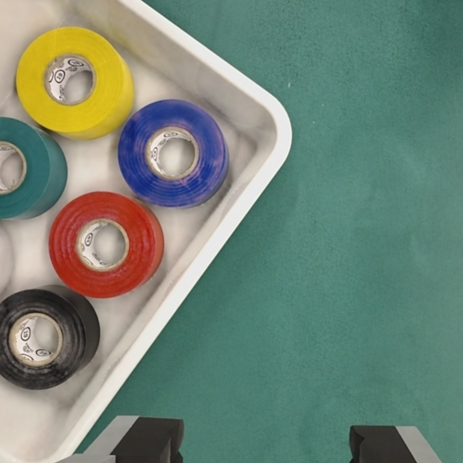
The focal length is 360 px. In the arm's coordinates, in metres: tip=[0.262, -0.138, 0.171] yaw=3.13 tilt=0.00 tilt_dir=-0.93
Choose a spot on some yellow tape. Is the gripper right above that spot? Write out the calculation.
Yellow tape: at (104, 107)
Going straight down, the gripper lands at: (276, 301)
Gap right in the image ≈ -0.125 m
Gap up in the image ≈ 0.135 m
Image right, in the arm's axes = (cos(yaw), sin(yaw)) = (cos(3.13), sin(3.13)) = (-1.000, 0.012)
Image up, in the arm's axes = (-sin(yaw), cos(yaw)) = (-0.012, -1.000)
Move = gap right × image right + gap up × image up = -0.125 × (-1.000, 0.012) + 0.135 × (-0.012, -1.000) = (0.123, -0.137) m
Goal = tip + move = (0.262, -0.138) + (0.123, -0.137) = (0.385, -0.275) m
Length of the move = √(0.123² + (-0.137)²) = 0.184 m
Lined up (within 0.02 m)? 0.184 ≥ 0.02, so no
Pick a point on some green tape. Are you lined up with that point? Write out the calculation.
Green tape: at (40, 169)
Going straight down, the gripper lands at: (276, 301)
Gap right in the image ≈ -0.167 m
Gap up in the image ≈ 0.090 m
Image right, in the arm's axes = (cos(yaw), sin(yaw)) = (cos(3.13), sin(3.13)) = (-1.000, 0.012)
Image up, in the arm's axes = (-sin(yaw), cos(yaw)) = (-0.012, -1.000)
Move = gap right × image right + gap up × image up = -0.167 × (-1.000, 0.012) + 0.090 × (-0.012, -1.000) = (0.166, -0.092) m
Goal = tip + move = (0.262, -0.138) + (0.166, -0.092) = (0.428, -0.230) m
Length of the move = √(0.166² + (-0.092)²) = 0.190 m
Lined up (within 0.02 m)? 0.190 ≥ 0.02, so no
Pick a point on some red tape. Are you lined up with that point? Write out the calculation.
Red tape: at (70, 227)
Going straight down, the gripper lands at: (276, 301)
Gap right in the image ≈ -0.145 m
Gap up in the image ≈ 0.050 m
Image right, in the arm's axes = (cos(yaw), sin(yaw)) = (cos(3.13), sin(3.13)) = (-1.000, 0.012)
Image up, in the arm's axes = (-sin(yaw), cos(yaw)) = (-0.012, -1.000)
Move = gap right × image right + gap up × image up = -0.145 × (-1.000, 0.012) + 0.050 × (-0.012, -1.000) = (0.144, -0.052) m
Goal = tip + move = (0.262, -0.138) + (0.144, -0.052) = (0.406, -0.190) m
Length of the move = √(0.144² + (-0.052)²) = 0.153 m
Lined up (within 0.02 m)? 0.153 ≥ 0.02, so no
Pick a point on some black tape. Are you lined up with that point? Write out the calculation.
Black tape: at (32, 368)
Going straight down, the gripper lands at: (276, 301)
Gap right in the image ≈ -0.167 m
Gap up in the image ≈ -0.049 m
Image right, in the arm's axes = (cos(yaw), sin(yaw)) = (cos(3.13), sin(3.13)) = (-1.000, 0.012)
Image up, in the arm's axes = (-sin(yaw), cos(yaw)) = (-0.012, -1.000)
Move = gap right × image right + gap up × image up = -0.167 × (-1.000, 0.012) + (-0.049) × (-0.012, -1.000) = (0.168, 0.047) m
Goal = tip + move = (0.262, -0.138) + (0.168, 0.047) = (0.430, -0.091) m
Length of the move = √(0.168² + 0.047²) = 0.174 m
Lined up (within 0.02 m)? 0.174 ≥ 0.02, so no
